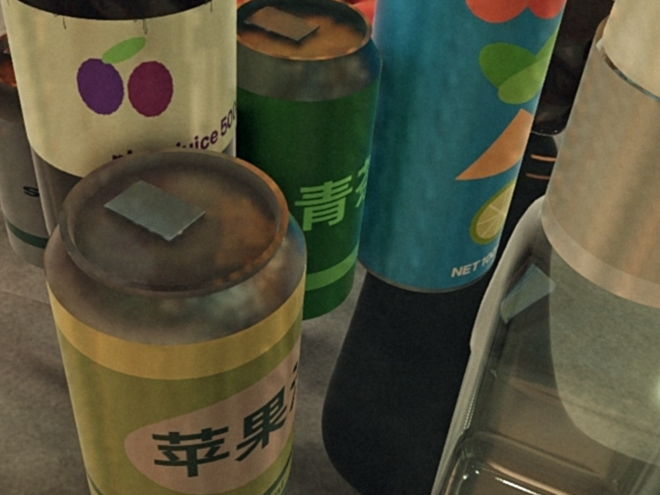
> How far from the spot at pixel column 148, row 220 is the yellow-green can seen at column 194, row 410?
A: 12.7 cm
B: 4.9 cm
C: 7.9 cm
B
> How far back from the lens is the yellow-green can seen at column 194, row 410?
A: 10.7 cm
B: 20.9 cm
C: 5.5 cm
B
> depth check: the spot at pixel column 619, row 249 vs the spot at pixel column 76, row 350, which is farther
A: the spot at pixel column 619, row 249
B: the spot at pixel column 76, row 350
B
